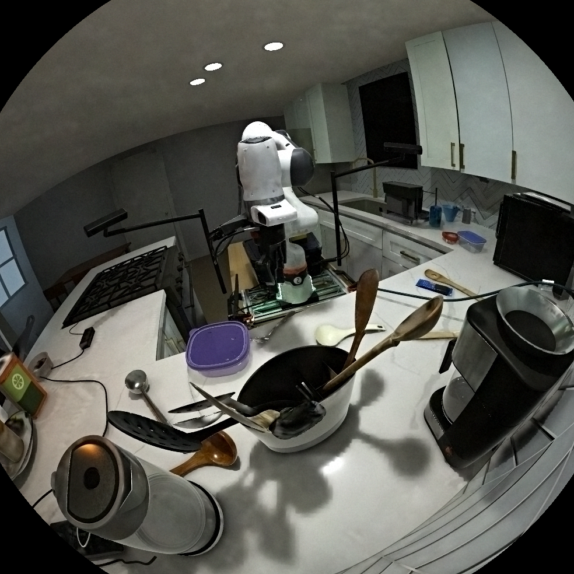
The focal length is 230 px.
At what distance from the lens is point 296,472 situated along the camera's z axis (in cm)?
31.8

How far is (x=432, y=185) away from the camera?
149.6cm

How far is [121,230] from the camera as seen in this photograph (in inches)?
28.22

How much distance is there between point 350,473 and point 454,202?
1.837 metres

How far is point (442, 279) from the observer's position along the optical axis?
73.9cm

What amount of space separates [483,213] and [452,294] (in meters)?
1.079

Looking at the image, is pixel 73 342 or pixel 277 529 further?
pixel 73 342

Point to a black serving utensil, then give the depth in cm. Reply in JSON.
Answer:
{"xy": [305, 415], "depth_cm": 26.0}

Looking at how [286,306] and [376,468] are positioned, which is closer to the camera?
[376,468]

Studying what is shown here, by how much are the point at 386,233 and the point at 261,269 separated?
1.210 meters

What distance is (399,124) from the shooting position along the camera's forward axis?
149.0cm

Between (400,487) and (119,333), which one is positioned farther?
(119,333)

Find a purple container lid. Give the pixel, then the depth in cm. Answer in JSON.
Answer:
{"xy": [210, 348], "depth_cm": 55.8}

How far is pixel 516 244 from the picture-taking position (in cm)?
61.5

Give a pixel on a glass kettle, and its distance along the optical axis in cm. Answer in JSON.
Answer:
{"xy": [136, 490], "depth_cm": 12.9}

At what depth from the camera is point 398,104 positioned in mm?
1377

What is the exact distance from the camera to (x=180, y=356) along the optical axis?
2.014ft

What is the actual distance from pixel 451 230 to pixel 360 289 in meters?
1.212

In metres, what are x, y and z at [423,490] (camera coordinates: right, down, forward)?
(0.225, 0.338, 0.232)

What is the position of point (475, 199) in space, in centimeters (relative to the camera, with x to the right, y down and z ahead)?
(131.5, -61.6, 117.5)

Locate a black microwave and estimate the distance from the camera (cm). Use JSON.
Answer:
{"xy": [544, 242], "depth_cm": 48.6}

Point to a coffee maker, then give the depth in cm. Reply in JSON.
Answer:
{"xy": [497, 411], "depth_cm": 16.9}
